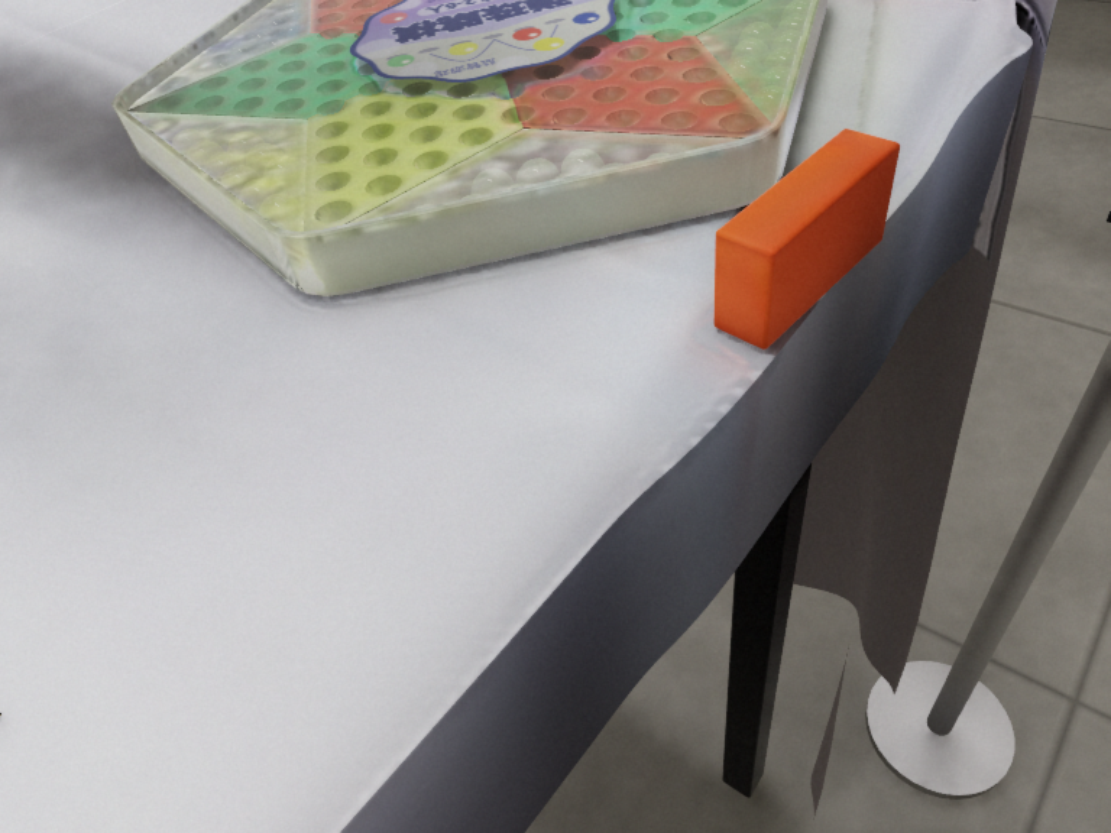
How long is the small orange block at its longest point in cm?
6.2 cm.
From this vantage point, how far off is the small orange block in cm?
18.8 cm.
